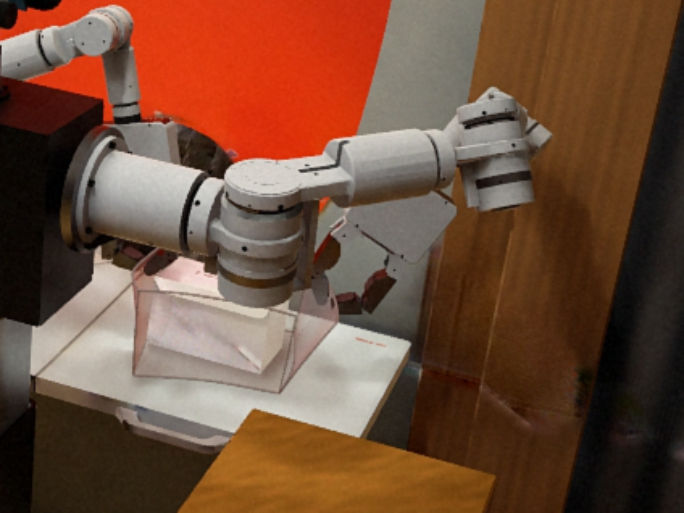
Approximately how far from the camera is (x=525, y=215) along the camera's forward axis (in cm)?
251.3

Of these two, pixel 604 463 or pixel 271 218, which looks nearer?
pixel 271 218

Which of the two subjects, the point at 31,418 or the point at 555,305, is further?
the point at 555,305

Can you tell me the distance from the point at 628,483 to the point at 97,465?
1.13m

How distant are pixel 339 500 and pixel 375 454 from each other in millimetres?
142

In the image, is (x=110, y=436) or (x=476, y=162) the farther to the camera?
(x=110, y=436)

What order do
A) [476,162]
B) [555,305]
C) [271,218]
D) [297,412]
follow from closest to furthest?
[271,218], [476,162], [297,412], [555,305]

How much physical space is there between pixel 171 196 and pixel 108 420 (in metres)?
1.27

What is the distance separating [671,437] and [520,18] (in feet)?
2.72

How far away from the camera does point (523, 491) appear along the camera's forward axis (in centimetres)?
272.9

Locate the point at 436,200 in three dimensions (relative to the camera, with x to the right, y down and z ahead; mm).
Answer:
(157, -93, 2342)

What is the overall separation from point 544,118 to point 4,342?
1.00 meters

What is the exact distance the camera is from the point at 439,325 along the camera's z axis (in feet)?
8.74

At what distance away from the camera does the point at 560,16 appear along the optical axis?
2.36 meters

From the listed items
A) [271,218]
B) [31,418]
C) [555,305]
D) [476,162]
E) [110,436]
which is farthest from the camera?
[110,436]

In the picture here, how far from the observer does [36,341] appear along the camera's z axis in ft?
8.05

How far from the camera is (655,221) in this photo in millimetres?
2466

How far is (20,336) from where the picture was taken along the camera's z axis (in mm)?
2050

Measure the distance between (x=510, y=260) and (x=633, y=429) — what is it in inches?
15.64

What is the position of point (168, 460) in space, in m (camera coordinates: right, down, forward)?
(-0.367, 0.431, 2.981)

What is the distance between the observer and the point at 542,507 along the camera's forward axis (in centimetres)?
273.0

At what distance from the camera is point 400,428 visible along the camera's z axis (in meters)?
2.79

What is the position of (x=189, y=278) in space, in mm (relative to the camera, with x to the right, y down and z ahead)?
(-265, 38, 2449)
